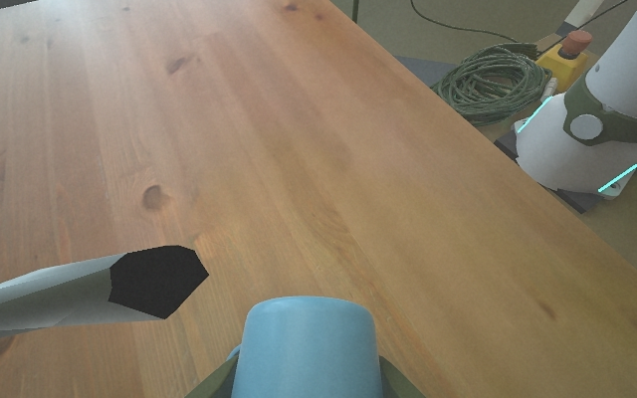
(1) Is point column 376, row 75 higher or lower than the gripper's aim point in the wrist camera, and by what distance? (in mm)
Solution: Up 267 millimetres
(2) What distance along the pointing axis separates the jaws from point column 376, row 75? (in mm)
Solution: 186 millimetres
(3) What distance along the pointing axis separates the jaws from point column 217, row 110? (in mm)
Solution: 158 millimetres
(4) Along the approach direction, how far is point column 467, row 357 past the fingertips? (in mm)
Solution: 25 millimetres
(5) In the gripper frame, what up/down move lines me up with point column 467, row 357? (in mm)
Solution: Down 10 millimetres
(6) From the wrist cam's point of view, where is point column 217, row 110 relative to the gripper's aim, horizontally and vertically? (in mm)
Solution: Left 115 millimetres, up 211 millimetres
